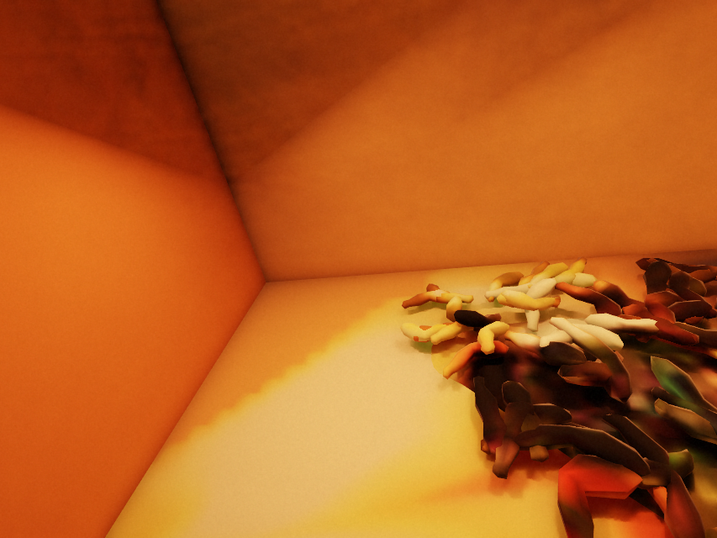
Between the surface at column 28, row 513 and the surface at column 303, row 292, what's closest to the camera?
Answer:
The surface at column 28, row 513.
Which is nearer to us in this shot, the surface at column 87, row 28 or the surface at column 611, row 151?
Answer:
The surface at column 87, row 28.
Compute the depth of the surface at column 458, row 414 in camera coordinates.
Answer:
231mm.
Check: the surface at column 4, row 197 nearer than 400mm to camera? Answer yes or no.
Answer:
Yes.
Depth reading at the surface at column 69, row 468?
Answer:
182mm.
